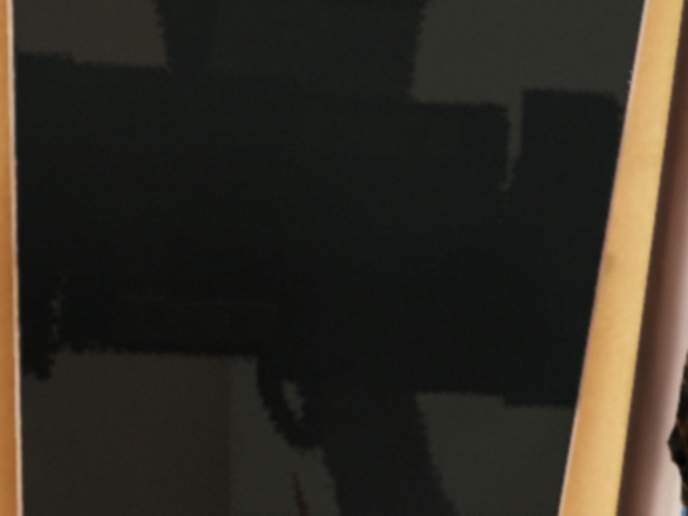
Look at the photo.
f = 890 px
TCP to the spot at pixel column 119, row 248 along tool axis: 1.1 centimeters
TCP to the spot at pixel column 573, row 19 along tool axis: 2.1 centimeters
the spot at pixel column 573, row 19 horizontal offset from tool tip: 3.3 centimeters to the right
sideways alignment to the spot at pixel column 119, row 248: 2.0 centimeters to the left
